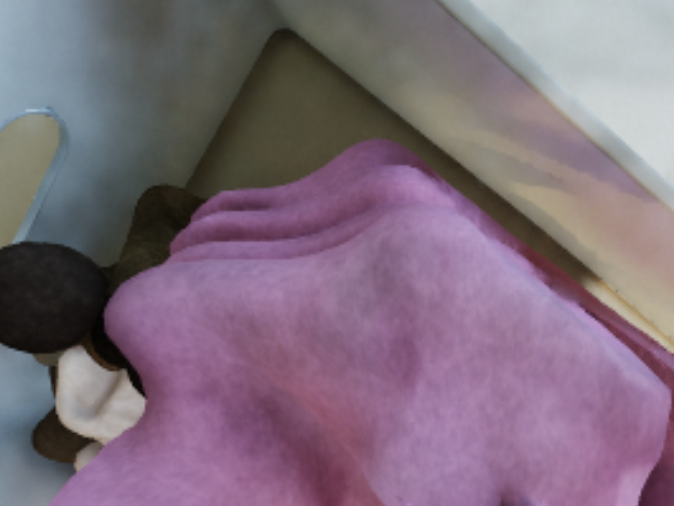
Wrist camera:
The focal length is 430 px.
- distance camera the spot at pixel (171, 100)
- around 23 cm
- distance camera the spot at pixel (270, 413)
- around 10 cm
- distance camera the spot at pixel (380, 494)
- around 8 cm
